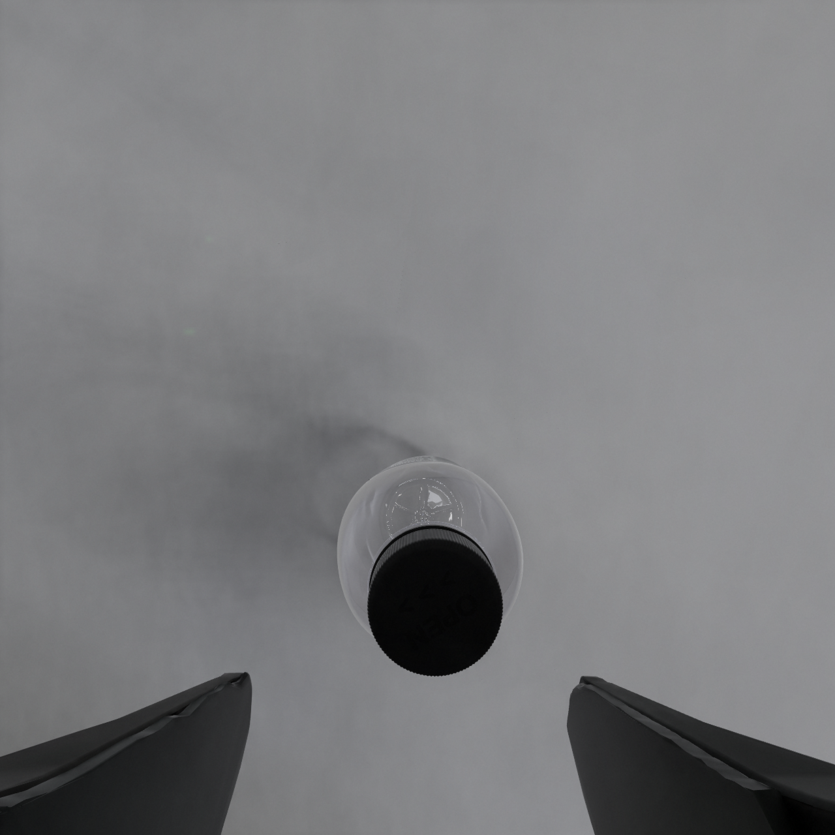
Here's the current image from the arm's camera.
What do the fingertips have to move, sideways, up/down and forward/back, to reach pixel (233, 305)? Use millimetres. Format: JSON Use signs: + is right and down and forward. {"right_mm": -90, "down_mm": -15, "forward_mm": 201}
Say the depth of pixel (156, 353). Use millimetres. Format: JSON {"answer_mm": 283}
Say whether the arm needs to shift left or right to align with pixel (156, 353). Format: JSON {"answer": "left"}
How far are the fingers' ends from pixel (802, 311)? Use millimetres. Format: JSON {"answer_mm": 281}
